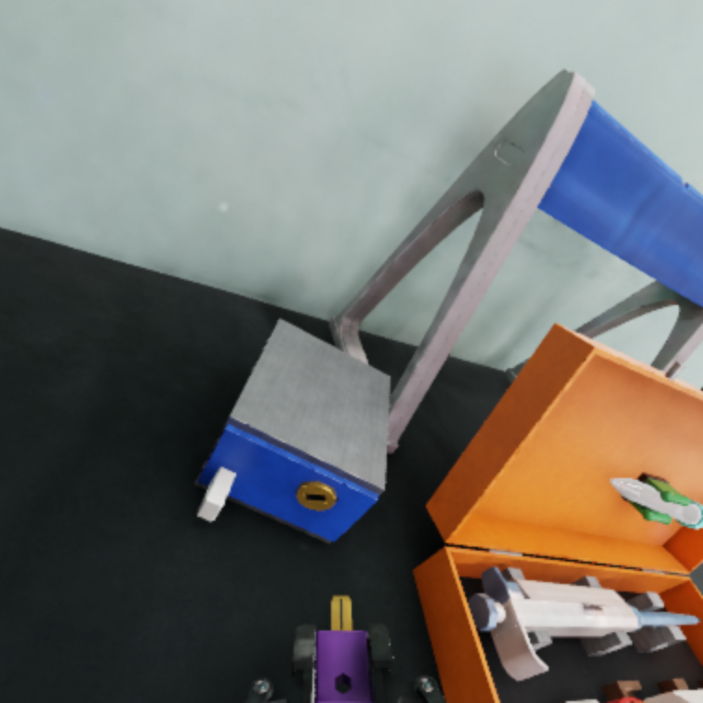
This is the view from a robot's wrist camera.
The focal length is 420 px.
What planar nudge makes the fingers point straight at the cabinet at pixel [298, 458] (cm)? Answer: Left by 2.1 cm, up by 6.0 cm.
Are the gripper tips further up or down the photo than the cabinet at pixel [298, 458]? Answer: Down.
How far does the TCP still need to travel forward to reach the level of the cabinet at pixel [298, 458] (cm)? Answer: About 5.7 cm.
